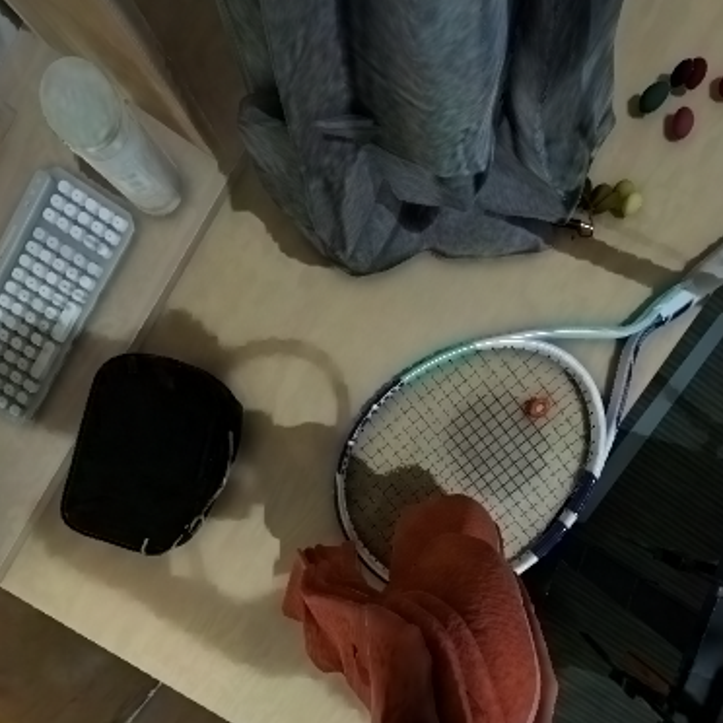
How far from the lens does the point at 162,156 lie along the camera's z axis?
18.80 inches

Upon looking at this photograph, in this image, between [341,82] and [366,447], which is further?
[366,447]

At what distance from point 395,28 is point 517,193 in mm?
239

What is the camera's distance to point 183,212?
1.679ft

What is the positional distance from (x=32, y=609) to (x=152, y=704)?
310 mm

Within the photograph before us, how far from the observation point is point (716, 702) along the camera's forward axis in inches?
12.86

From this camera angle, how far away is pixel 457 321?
1.541ft

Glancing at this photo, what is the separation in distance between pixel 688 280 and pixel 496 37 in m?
0.360

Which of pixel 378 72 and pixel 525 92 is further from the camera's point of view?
pixel 525 92

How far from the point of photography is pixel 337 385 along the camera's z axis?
0.469 metres

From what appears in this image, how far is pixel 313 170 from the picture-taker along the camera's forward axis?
31.9 cm

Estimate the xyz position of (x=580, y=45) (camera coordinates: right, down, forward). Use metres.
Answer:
(0.149, -0.188, 0.297)

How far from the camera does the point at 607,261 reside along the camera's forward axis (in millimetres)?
465

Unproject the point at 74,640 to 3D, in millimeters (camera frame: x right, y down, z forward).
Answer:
(-551, 559, 647)

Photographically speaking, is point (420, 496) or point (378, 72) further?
point (420, 496)

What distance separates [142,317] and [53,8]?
251 mm

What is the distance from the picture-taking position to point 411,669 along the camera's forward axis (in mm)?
84
